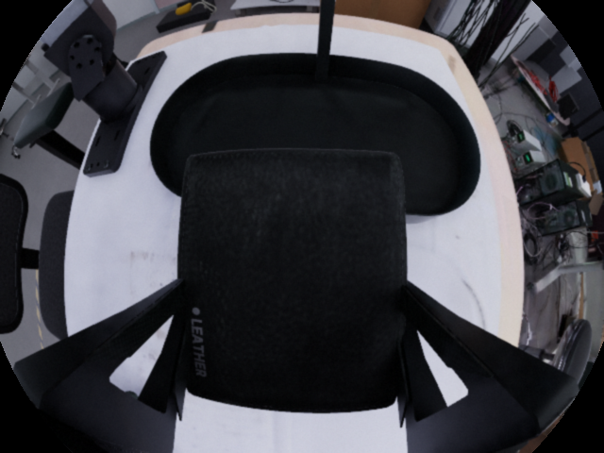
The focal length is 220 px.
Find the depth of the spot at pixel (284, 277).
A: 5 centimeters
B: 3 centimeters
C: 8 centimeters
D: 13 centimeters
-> C: 8 centimeters
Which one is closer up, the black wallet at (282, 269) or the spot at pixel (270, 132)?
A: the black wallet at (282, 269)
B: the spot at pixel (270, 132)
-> A: the black wallet at (282, 269)
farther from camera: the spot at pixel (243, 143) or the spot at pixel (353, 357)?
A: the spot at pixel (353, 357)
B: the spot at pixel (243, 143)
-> B: the spot at pixel (243, 143)
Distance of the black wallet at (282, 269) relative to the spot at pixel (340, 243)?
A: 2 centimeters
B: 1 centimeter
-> A: 2 centimeters
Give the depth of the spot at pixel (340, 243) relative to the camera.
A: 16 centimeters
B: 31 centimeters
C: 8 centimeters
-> C: 8 centimeters
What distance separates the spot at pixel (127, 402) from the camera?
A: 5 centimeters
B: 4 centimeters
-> B: 4 centimeters
